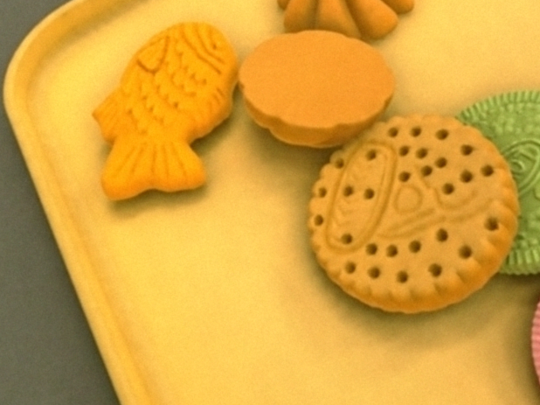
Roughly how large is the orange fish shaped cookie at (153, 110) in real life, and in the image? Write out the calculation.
Actual span: about 4.3 cm
Opposite edges: (93, 118), (232, 100)
Span in pixels = sqrt((232 - 93)^2 + (118 - 100)^2) = 140 px
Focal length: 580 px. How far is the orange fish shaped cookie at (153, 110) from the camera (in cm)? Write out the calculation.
Distance from the camera = focal length * actual span / span in pixels = 580 * 4.3 / 140 = 17.8 cm
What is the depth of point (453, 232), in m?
0.125
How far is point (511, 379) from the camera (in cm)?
12.7
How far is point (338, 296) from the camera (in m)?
0.146
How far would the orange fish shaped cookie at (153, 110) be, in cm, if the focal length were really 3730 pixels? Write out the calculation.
Distance from the camera = focal length * actual span / span in pixels = 3730 * 4.3 / 140 = 114.6 cm
